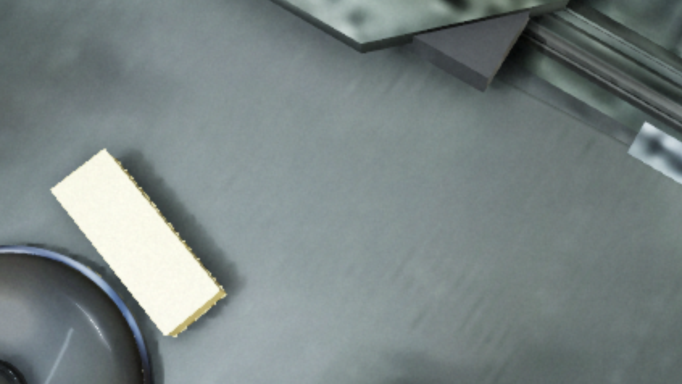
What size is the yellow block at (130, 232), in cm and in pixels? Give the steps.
Actual span ≈ 7.8 cm
Opposite edges: (79, 168), (198, 317)
Span in the image = √((198 − 79)² + (317 − 168)²) = 191 px
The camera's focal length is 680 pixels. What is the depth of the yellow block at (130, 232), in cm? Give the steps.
Distance from the camera = focal length × actual span / span in the image = 680 × 7.8 / 191 = 27.8 cm
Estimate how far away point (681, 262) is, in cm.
28.1
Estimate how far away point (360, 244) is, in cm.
28.2
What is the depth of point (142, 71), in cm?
29.9
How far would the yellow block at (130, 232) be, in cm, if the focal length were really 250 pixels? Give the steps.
Distance from the camera = focal length × actual span / span in the image = 250 × 7.8 / 191 = 10.2 cm
